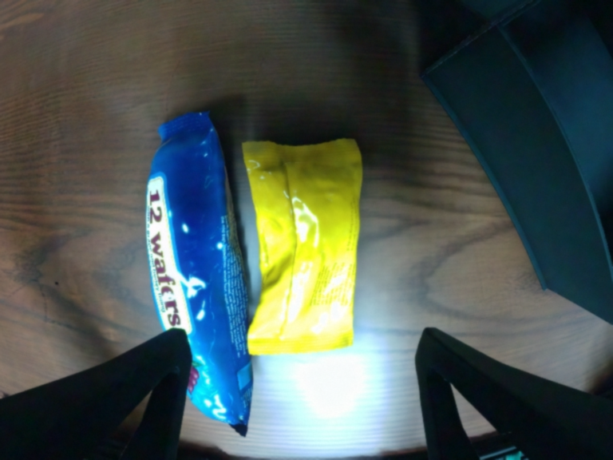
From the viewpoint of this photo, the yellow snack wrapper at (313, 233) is 15 centimeters away.
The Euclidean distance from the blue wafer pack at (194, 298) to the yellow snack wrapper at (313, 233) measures 7 centimeters.
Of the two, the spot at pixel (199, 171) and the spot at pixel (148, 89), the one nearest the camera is the spot at pixel (199, 171).
